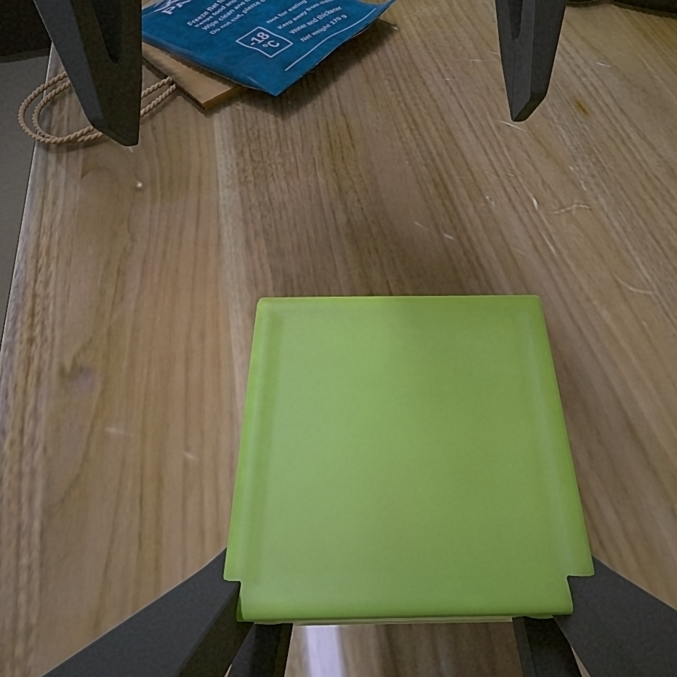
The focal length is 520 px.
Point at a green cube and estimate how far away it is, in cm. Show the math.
Position in the image: (347, 433)
Edges: (237, 462), (572, 458)
Apparent span = √((572 − 237)² + (462 − 458)²) = 335 px
Physical span ≈ 5.3 cm
Distance = focal length × physical span / apparent span = 520 × 5.3 / 335 = 8.2 cm
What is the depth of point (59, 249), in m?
0.27
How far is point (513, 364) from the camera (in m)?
0.09
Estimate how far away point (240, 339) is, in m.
0.24
